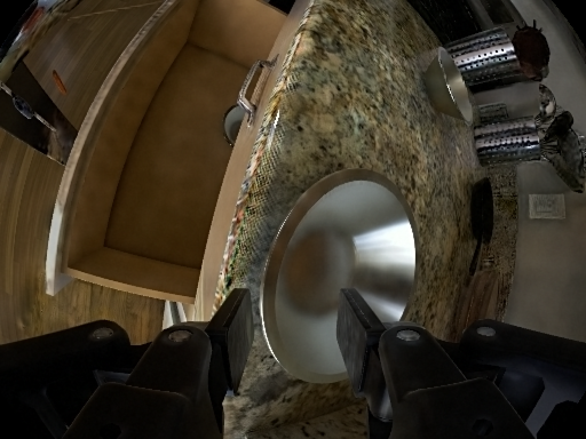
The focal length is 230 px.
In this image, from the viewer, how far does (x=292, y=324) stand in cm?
14.8

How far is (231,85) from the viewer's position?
57.1 centimetres

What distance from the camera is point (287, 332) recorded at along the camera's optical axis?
0.132m

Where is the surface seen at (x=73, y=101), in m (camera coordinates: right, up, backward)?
(-0.980, 0.529, -0.617)

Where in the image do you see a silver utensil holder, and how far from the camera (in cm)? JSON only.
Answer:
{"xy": [489, 159], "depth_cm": 42.8}

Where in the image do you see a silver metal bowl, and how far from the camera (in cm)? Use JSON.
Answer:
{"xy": [448, 86], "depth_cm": 23.8}

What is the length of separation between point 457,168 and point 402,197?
30.6 cm

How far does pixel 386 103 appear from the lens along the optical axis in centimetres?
22.7

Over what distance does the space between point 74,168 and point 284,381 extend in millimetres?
347

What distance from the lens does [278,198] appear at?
6.21 inches

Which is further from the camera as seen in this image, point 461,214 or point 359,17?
point 461,214

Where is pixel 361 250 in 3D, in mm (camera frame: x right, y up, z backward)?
(58, -27, -191)

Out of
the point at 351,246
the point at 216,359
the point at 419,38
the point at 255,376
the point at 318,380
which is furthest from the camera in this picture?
the point at 419,38

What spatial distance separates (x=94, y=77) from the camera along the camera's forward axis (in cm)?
65.4

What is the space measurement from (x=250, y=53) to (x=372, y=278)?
2.118 ft

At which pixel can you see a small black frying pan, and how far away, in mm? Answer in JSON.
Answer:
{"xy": [485, 202], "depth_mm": 453}

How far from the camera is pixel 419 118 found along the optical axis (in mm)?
270

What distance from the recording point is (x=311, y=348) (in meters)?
0.141

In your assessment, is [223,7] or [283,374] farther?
[223,7]

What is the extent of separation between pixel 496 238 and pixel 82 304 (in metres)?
1.503
